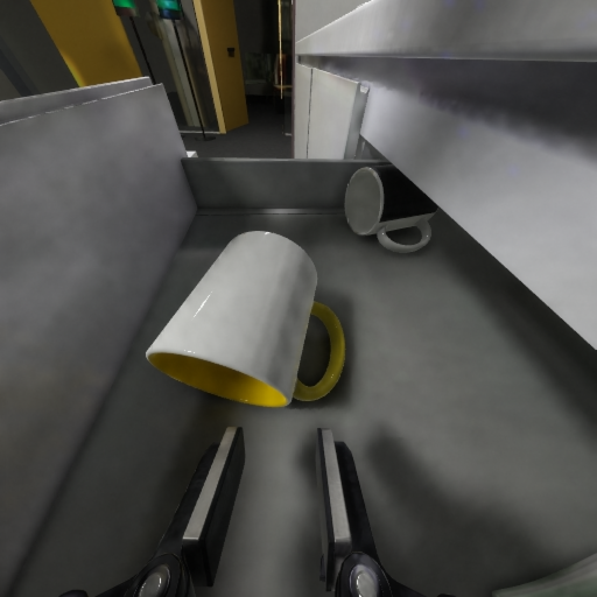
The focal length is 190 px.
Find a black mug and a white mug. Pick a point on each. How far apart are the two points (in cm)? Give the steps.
Black mug: at (387, 192), depth ≈ 21.9 cm
White mug: at (258, 360), depth ≈ 8.6 cm
Difference across the image ≈ 18.8 cm
Depth difference = 21.9 - 8.6 = 13.3 cm
Straight-line distance = √(difference across the image² + depth difference²) = √(18.8² + 13.3²) = 23.0 cm
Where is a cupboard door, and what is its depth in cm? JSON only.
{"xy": [336, 131], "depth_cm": 34.1}
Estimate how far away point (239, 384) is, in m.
0.146
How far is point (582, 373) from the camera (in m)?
0.164
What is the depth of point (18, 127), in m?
0.100
